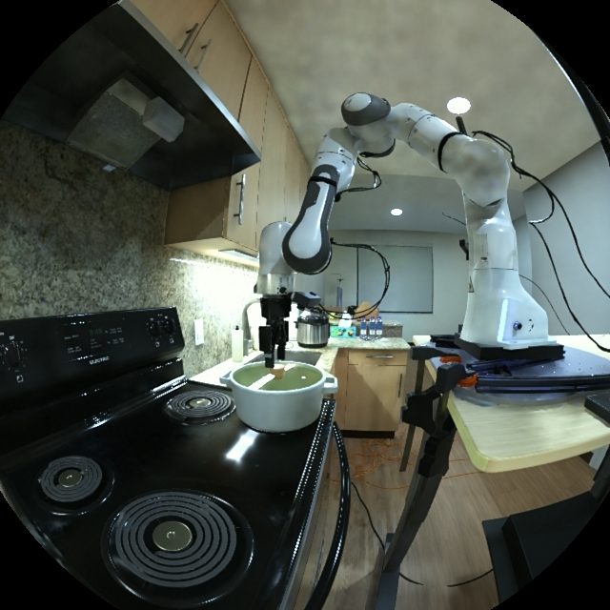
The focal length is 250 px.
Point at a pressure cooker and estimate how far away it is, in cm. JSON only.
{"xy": [309, 325], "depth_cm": 173.3}
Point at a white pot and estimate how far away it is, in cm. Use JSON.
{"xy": [293, 414], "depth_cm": 50.6}
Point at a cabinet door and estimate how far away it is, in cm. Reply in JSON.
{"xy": [373, 404], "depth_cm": 181.9}
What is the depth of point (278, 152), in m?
1.257
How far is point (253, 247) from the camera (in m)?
1.007
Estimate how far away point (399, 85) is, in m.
0.946
